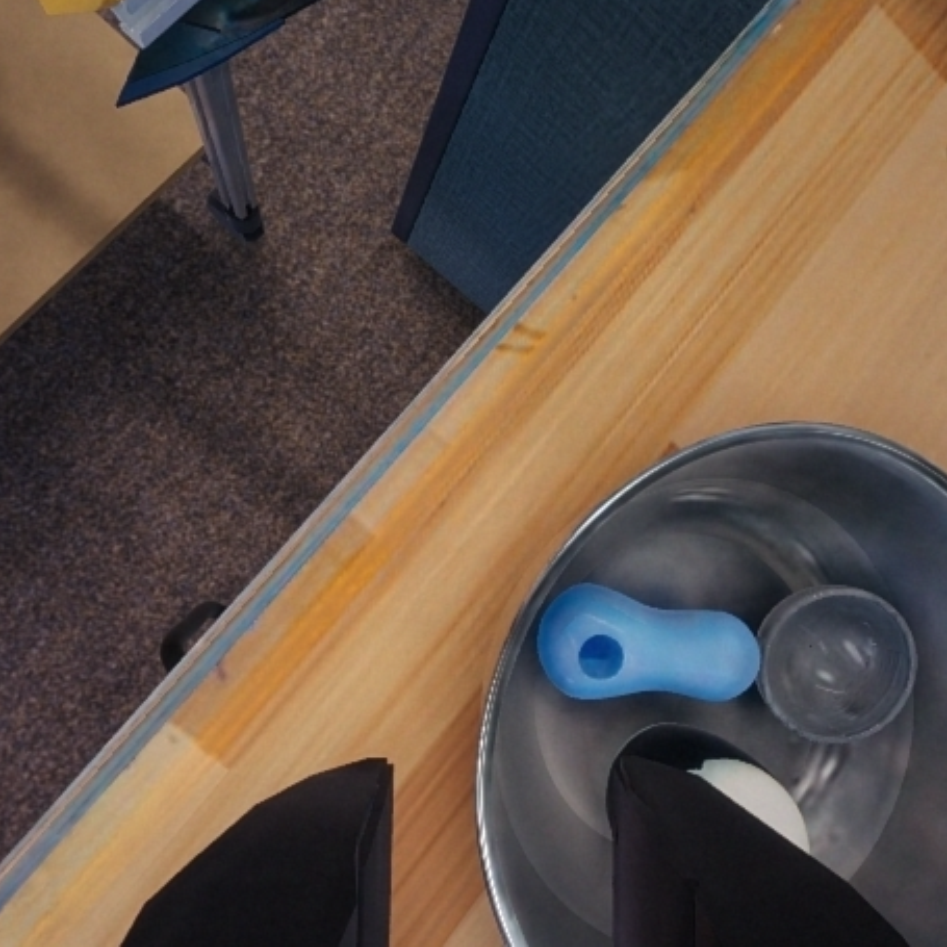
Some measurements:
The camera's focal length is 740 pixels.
(1) Pixel x=837, y=340: left or right of the hand?
Solution: Right.
(2) If the hand keeps moving straight where it points, how far until the fingertips are level with pixel x=837, y=340 in centimetres? Roughly is fine.
Solution: 9 cm.
(3) Find the gripper-frame vertical offset from the pointing axis to pixel x=837, y=340. (Unit: centimetres) Roughly is fine.
Solution: Up 9 cm.
